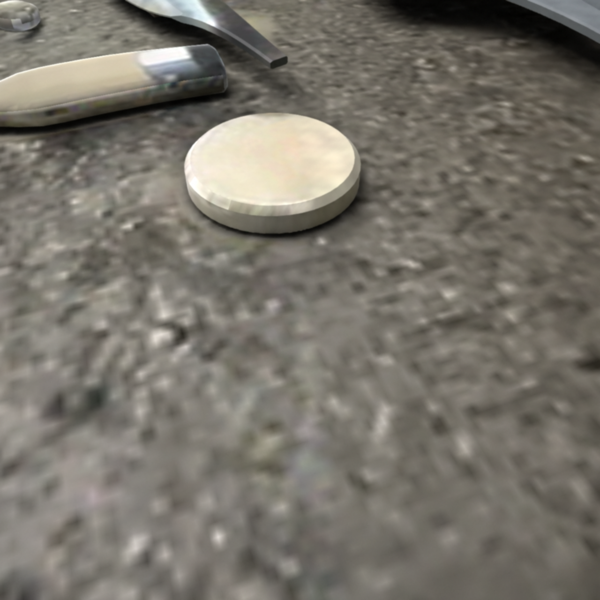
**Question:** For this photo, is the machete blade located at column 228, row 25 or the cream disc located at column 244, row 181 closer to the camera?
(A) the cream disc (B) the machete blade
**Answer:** (A)

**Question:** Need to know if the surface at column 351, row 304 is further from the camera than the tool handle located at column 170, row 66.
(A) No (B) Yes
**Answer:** (A)

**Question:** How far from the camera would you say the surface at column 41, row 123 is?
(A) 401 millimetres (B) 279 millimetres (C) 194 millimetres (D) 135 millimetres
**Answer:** (C)

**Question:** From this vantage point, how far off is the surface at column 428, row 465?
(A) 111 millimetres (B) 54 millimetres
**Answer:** (A)

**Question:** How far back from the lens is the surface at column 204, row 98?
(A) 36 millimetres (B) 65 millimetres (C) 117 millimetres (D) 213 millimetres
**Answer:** (D)

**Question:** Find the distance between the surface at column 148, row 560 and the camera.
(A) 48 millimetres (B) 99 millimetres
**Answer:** (B)

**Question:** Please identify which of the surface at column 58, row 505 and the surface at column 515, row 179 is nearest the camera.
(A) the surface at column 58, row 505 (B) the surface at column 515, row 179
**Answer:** (A)

